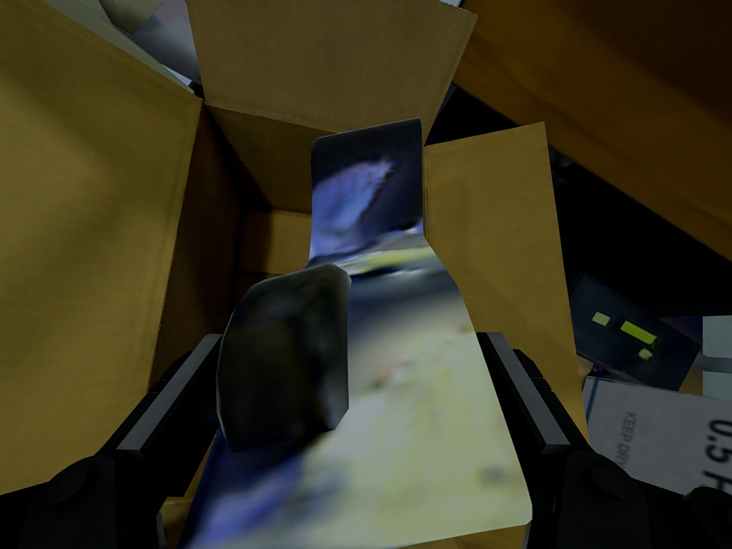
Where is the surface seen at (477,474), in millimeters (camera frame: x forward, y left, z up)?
(64, -26, -47)

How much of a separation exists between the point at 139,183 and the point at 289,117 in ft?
0.45

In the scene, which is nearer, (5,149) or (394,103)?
(5,149)

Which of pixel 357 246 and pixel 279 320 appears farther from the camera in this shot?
pixel 357 246

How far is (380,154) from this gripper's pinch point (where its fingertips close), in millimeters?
131

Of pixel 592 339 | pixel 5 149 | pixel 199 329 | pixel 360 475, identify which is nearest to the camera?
pixel 360 475

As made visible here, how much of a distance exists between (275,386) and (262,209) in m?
0.41

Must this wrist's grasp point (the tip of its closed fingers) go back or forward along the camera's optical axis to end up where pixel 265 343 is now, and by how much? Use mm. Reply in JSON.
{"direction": "back", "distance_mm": 21}

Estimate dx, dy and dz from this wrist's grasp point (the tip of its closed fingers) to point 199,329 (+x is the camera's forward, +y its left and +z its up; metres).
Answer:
(0.180, 0.167, -0.033)

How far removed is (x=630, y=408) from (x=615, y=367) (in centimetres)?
9.3

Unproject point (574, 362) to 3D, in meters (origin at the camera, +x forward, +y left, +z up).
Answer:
(0.205, -0.158, -0.067)

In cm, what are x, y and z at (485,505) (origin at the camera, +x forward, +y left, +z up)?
(6.0, -2.7, -5.1)

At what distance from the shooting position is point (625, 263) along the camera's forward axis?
0.47m

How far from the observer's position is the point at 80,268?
0.544 ft

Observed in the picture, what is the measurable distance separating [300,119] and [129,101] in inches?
4.97

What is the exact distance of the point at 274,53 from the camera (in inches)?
8.48

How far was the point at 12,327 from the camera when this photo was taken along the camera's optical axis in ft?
0.47

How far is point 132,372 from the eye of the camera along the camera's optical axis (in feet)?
0.58

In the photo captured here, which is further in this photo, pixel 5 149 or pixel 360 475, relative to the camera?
pixel 5 149

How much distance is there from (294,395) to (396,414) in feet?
0.09

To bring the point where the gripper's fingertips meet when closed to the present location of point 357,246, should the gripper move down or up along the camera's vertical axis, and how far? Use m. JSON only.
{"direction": "up", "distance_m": 0.042}

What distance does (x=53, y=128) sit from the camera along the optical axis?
0.16 meters

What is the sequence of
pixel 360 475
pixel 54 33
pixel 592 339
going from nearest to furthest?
pixel 360 475 < pixel 54 33 < pixel 592 339

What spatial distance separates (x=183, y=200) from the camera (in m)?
0.21

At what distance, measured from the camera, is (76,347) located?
0.525 feet

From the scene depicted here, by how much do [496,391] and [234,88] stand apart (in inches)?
11.38

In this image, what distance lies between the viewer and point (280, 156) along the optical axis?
306mm
